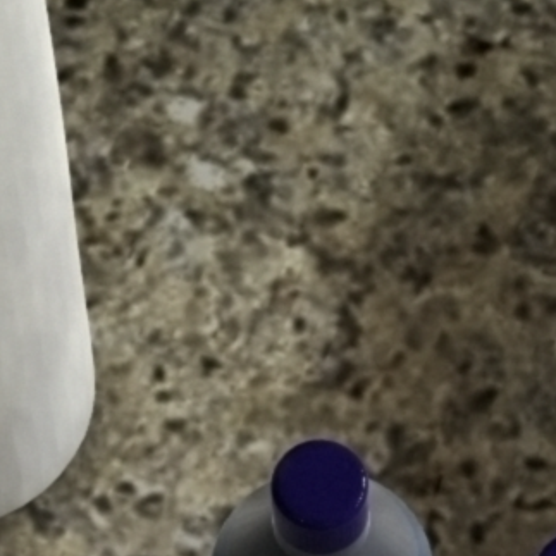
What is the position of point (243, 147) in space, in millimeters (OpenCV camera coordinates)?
(-10, -39, 1220)

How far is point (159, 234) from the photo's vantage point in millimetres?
1208

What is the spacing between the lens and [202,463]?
117.5cm

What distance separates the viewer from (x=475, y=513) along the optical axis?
1.168 m

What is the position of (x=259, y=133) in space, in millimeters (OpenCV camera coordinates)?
(-6, -43, 1222)

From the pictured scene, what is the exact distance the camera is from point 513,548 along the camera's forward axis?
1.163 metres

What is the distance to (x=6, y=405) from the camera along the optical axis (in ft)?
3.609

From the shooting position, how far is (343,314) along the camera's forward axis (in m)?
1.196

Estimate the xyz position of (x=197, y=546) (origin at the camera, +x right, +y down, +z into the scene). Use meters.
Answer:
(-0.023, 0.076, 1.164)

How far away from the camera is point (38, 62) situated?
97.9 centimetres

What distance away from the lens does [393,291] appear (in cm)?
119.9

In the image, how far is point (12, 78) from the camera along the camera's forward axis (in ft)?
3.161
